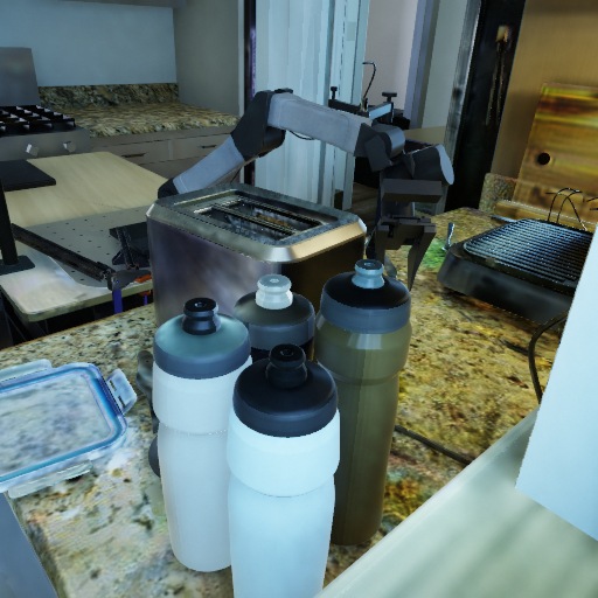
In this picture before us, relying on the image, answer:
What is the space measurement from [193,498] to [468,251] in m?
0.640

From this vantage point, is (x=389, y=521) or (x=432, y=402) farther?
(x=432, y=402)

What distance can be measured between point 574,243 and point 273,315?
2.424ft

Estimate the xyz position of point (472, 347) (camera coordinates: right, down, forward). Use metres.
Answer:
(0.256, 0.071, 0.781)

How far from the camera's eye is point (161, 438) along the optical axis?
39.3 centimetres

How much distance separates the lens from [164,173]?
8.195 ft

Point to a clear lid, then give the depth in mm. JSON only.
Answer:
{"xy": [85, 407], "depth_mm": 618}

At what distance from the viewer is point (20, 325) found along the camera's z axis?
1739mm

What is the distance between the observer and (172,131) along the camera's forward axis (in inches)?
96.36

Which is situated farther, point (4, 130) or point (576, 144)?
point (4, 130)

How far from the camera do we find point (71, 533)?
471 mm

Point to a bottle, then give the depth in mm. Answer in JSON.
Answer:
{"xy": [292, 542], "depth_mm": 345}

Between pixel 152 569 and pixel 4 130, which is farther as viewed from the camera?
pixel 4 130

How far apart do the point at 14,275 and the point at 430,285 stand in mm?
856

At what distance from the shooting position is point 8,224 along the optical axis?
111.2cm

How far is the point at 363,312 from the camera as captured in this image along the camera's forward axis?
1.198 feet

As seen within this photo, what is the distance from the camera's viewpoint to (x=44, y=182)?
168.7 cm

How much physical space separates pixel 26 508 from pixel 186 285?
297mm

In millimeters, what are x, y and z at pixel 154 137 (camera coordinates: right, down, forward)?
(-654, -733, 2401)
